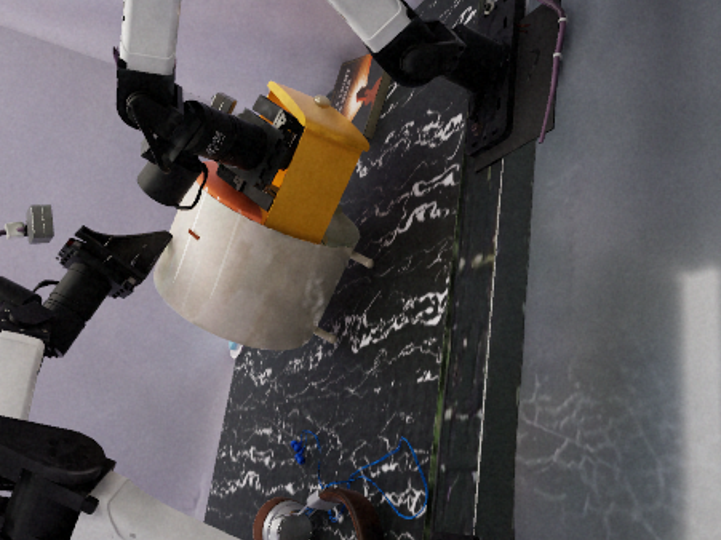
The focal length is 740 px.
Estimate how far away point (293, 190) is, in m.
0.892
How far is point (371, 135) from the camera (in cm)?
113.0
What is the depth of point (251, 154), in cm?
86.2
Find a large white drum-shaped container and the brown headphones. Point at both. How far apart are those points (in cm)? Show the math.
Large white drum-shaped container: pixel (224, 267), depth ≈ 91.5 cm
Brown headphones: pixel (274, 518), depth ≈ 90.3 cm
Gap in the image plane ≈ 31.4 cm
Depth gap = 91.5 - 90.3 = 1.2 cm
Total distance = √(gap in the image plane² + depth gap²) = √(31.4² + 1.2²) = 31.4 cm
